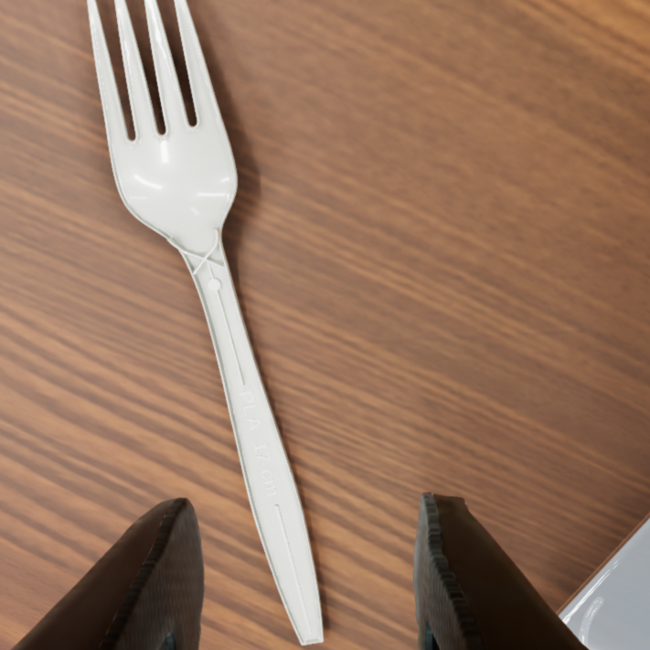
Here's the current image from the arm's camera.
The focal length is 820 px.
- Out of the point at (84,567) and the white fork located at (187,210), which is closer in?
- The white fork located at (187,210)
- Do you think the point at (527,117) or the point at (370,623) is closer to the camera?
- The point at (527,117)
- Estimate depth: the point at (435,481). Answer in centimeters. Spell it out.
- Twenty-two centimetres
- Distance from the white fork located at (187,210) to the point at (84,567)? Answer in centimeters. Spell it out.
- Eleven centimetres
